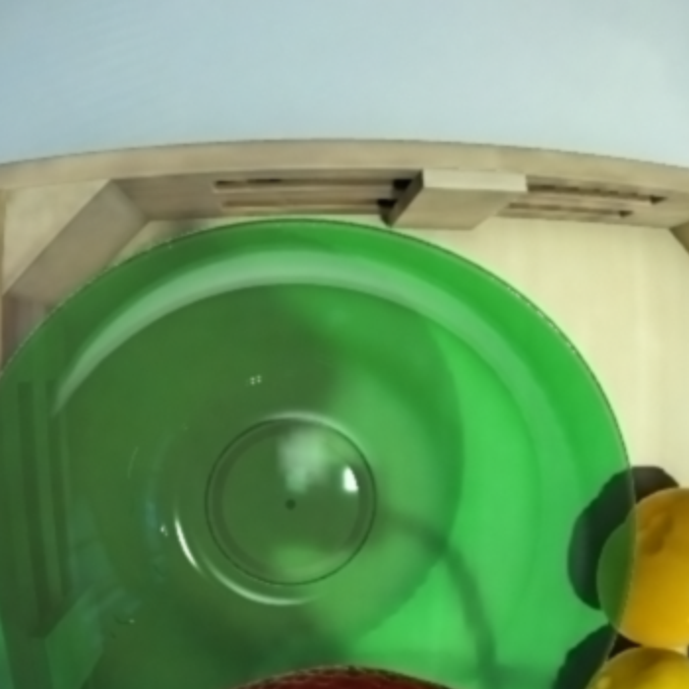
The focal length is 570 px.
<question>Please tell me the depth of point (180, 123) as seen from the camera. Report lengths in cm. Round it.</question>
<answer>It's about 19 cm away.</answer>
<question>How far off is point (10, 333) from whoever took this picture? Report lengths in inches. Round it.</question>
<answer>It's 5 in away.</answer>
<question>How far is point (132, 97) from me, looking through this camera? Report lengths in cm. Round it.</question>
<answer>19 cm.</answer>
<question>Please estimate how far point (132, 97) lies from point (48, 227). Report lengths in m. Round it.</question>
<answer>Just about 0.08 m.</answer>
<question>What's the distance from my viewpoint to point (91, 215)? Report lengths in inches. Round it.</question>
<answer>6 in from the camera.</answer>
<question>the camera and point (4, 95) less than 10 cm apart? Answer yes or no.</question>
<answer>no</answer>
